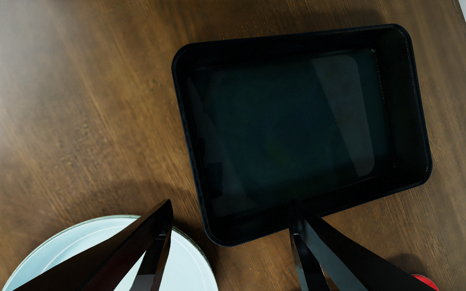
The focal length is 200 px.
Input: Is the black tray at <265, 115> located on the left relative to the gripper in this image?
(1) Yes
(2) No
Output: (2)
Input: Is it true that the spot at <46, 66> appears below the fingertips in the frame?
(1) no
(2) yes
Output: (1)
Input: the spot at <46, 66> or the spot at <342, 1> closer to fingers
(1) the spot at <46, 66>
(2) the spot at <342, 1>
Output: (1)
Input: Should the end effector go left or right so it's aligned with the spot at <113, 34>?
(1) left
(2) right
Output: (1)
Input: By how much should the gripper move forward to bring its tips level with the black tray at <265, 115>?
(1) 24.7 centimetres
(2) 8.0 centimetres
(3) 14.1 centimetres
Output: (3)
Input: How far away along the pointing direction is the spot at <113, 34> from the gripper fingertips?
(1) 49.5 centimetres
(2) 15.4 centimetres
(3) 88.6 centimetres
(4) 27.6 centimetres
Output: (2)
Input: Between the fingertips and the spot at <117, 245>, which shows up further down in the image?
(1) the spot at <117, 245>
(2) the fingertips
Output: (1)
